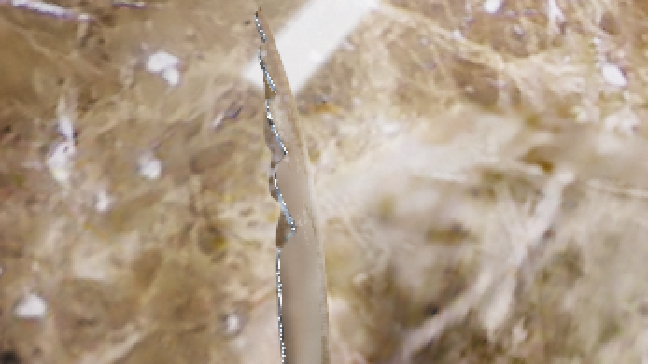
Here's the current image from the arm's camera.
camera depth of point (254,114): 267 millimeters.
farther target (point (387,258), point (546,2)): Point (546,2).
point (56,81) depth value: 270 millimeters.
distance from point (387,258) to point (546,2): 84 millimeters.
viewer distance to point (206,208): 252 millimeters.
